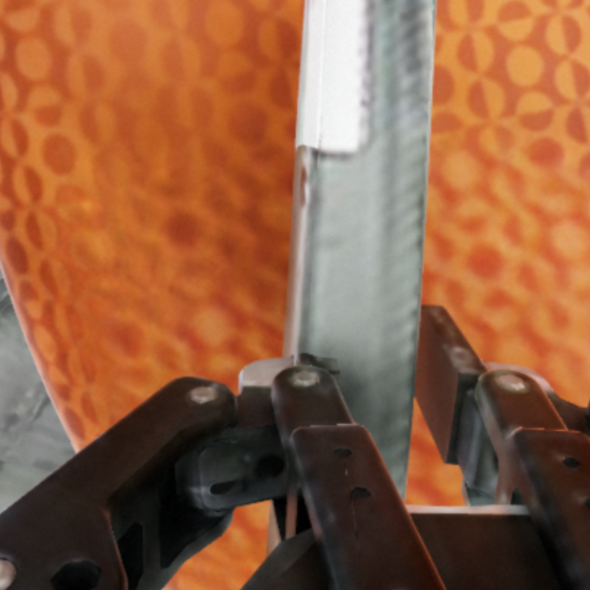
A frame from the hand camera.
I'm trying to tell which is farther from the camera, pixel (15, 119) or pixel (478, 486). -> Pixel (15, 119).
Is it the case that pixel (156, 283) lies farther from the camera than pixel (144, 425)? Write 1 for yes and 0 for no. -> 1
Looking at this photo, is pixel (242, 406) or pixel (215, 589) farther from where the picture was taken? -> Pixel (215, 589).
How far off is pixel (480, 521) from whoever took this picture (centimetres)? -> 9.9 cm.
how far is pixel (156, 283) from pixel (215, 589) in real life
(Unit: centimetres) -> 10.0 cm.
